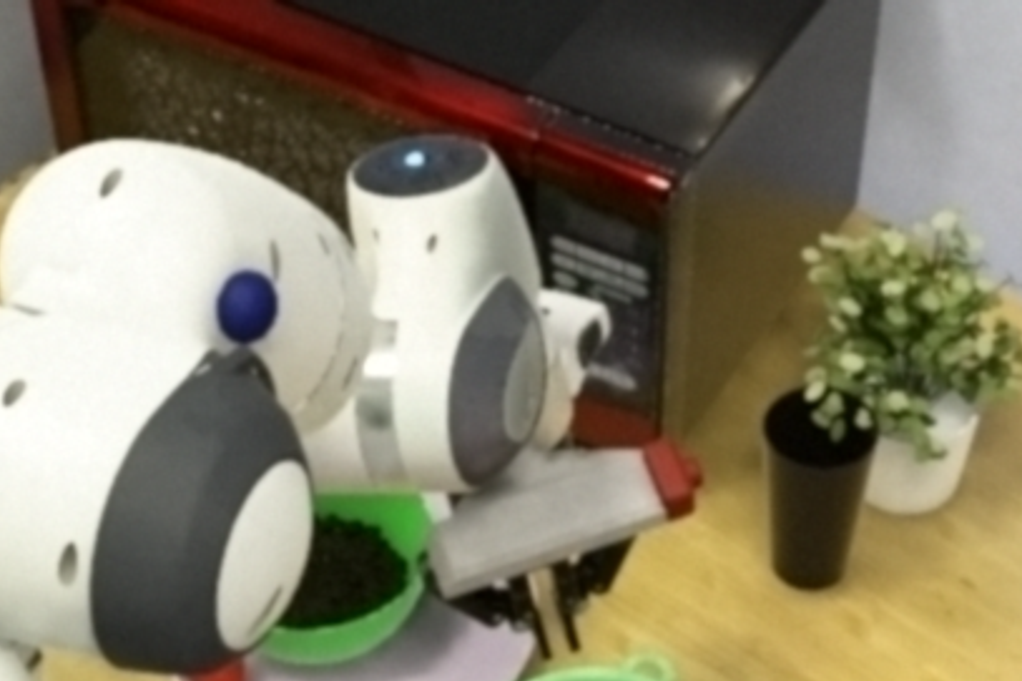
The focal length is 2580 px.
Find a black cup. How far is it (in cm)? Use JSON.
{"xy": [794, 453], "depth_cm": 174.4}
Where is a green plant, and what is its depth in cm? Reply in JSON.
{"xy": [912, 466], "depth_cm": 177.4}
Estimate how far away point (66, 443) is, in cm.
84.4
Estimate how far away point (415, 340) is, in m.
1.233
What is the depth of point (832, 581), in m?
1.771
